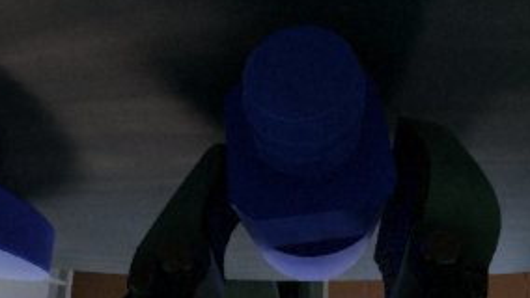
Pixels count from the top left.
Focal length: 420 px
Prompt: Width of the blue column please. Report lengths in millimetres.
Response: roughly 35 mm

